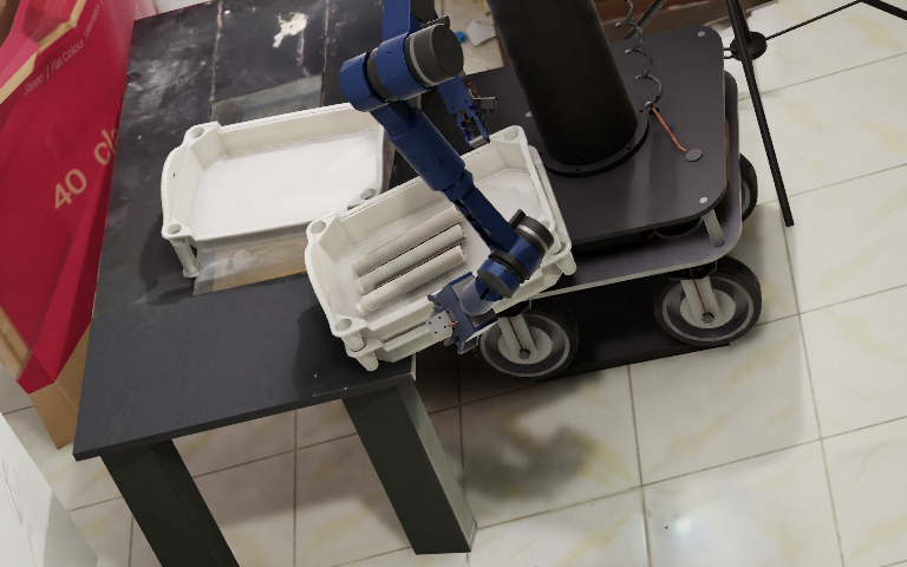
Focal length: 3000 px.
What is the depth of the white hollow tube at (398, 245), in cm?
471.4
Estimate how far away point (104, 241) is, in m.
5.109
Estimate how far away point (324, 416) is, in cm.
525.8
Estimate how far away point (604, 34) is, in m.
4.802
